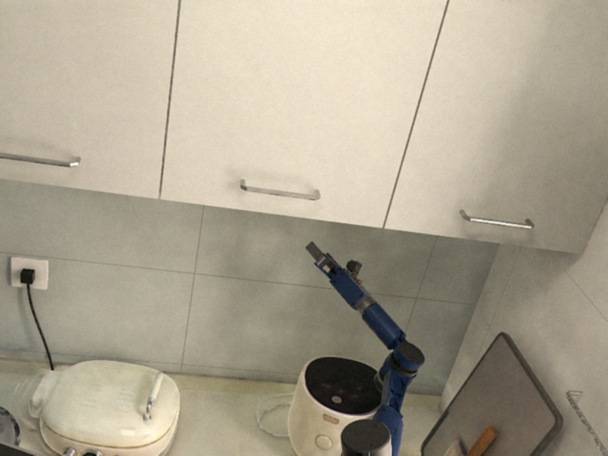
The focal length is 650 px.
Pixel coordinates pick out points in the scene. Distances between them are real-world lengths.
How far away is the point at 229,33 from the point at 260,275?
0.761m

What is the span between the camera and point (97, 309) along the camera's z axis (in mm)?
1684

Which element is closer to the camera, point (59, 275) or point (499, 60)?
point (499, 60)

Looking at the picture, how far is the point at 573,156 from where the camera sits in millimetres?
1233

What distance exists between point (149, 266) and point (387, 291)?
2.062 ft

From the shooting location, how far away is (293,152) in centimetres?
117.3

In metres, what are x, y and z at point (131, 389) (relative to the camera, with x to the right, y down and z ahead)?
(-0.429, 0.402, 1.612)

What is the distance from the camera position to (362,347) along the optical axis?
1.831 m

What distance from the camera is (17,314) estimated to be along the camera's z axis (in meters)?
1.667

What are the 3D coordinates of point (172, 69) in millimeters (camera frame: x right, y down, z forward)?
(-222, -269, 1100)

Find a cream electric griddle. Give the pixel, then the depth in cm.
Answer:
(123, 425), 152.3 cm

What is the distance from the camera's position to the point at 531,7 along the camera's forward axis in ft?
3.575

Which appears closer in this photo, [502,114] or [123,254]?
[502,114]

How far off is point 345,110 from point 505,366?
750mm

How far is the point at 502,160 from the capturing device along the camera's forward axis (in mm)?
1222

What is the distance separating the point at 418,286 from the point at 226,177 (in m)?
0.762

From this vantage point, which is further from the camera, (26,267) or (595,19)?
(26,267)

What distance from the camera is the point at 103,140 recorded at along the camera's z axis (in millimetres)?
1128
